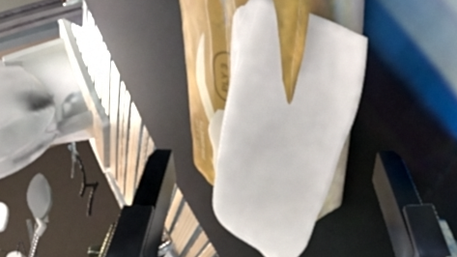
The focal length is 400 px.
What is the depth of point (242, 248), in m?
0.367
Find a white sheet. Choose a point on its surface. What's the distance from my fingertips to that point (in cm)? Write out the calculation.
Where the fingertips would meet: pixel (274, 166), depth: about 16.1 cm
White sheet: pixel (258, 167), depth: about 17.3 cm
Ahead = object depth - fingertip depth = 17.3 - 16.1 = 1.2 cm
Right of the fingertips: about -0.7 cm
Down from the fingertips: about 0.3 cm
Distance = sqrt(ahead^2 + right^2 + down^2) = sqrt(1.2^2 + (-0.7)^2 + 0.3^2) = 1.4 cm
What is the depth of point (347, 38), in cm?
14.4
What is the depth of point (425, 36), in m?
0.152
